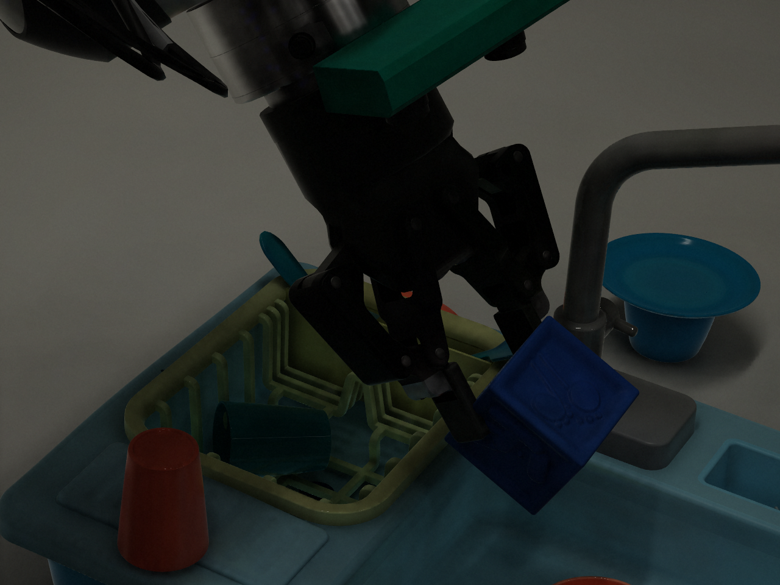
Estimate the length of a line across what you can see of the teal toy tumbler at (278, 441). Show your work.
Real span ≈ 6.4 cm
Opposite edges: (212, 436), (331, 446)
Span in pixels = √((331 - 212)² + (446 - 436)²) = 119 px
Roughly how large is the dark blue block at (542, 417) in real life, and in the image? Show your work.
Real span ≈ 7.4 cm
Opposite edges: (490, 479), (596, 354)
Span in pixels = √((596 - 490)² + (479 - 354)²) = 164 px
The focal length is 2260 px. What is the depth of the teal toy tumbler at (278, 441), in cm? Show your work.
Depth = focal length · real span / span in pixels = 2260 · 6.4 / 119 = 121.5 cm
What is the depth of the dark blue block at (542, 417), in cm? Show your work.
Depth = focal length · real span / span in pixels = 2260 · 7.4 / 164 = 102.0 cm
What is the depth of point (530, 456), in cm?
99.6
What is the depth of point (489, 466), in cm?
101.7
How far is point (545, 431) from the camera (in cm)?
97.9
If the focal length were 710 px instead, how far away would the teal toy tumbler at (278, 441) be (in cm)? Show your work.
Depth = focal length · real span / span in pixels = 710 · 6.4 / 119 = 38.2 cm
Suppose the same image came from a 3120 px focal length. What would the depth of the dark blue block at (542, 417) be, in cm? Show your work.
Depth = focal length · real span / span in pixels = 3120 · 7.4 / 164 = 140.8 cm
